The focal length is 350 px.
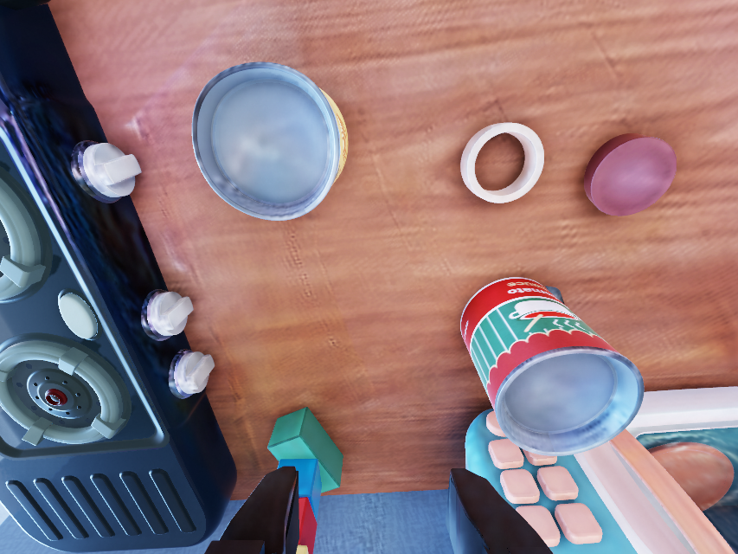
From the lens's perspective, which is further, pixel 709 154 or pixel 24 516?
pixel 24 516

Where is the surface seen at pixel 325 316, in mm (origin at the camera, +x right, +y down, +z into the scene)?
(-31, 28, 245)

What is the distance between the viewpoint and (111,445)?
0.242 metres

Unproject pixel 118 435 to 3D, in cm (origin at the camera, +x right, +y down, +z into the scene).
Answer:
(-17.6, 11.1, 23.9)

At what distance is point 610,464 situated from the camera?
0.708 feet

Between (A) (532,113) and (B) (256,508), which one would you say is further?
(A) (532,113)

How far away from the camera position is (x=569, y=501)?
195 mm

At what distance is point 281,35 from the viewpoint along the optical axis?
180mm

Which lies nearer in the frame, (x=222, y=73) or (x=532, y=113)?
(x=222, y=73)

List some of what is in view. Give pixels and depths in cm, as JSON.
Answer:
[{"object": "green block", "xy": [298, 428], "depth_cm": 25.7}, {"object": "round block", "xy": [644, 176], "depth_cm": 19.0}, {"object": "stove knob", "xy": [105, 174], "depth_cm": 17.8}, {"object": "ring", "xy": [534, 171], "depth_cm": 19.0}, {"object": "yellow pineapple can", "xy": [266, 145], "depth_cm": 15.7}, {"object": "tomato sauce can", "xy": [508, 346], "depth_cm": 17.8}]

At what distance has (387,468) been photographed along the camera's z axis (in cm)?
30.4

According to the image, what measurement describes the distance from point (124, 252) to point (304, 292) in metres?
0.110

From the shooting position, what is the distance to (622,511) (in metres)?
0.188

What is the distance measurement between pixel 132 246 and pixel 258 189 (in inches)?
4.09

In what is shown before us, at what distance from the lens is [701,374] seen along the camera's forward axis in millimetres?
259

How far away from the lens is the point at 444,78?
18.7 cm

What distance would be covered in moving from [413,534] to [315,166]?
29.7 cm

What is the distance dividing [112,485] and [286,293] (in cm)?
20.0
